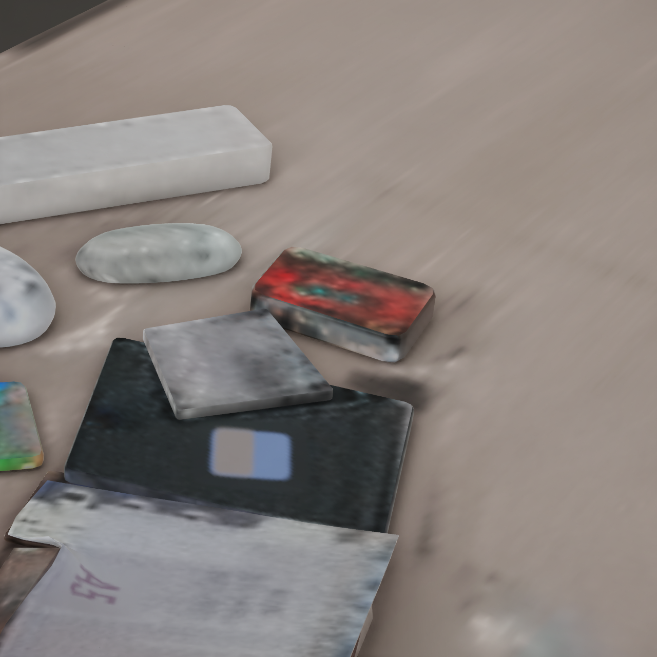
Input: Estimate the camera's range to the small red rectangular block seen at 355,302.
Output: Roughly 1.34 meters.
Input: Which lies at the greater depth: point 95,605 or the grey square slab seen at 184,358?
Output: Probably the grey square slab seen at 184,358.
Input: What's the depth to point 314,515?
Output: Looks like 1.16 meters.
Input: What's the camera depth reading for point 218,528?
Output: 1.13 meters.
Input: So how far away from us is point 24,656 in this picture?
Output: It's 1.00 meters away.
